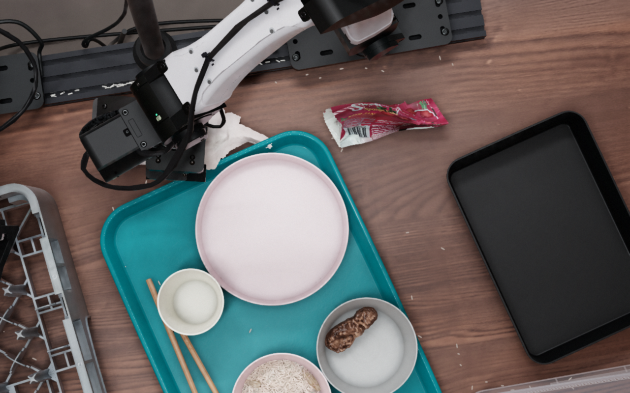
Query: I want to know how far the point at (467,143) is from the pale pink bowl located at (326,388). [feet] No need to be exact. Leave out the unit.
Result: 1
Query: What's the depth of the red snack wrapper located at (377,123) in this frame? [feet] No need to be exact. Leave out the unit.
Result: 5
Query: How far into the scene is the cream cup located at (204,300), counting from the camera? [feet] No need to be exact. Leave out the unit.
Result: 5
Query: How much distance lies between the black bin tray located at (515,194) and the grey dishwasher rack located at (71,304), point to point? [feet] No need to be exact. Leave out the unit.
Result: 2
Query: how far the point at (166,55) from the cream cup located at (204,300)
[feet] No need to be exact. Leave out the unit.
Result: 1
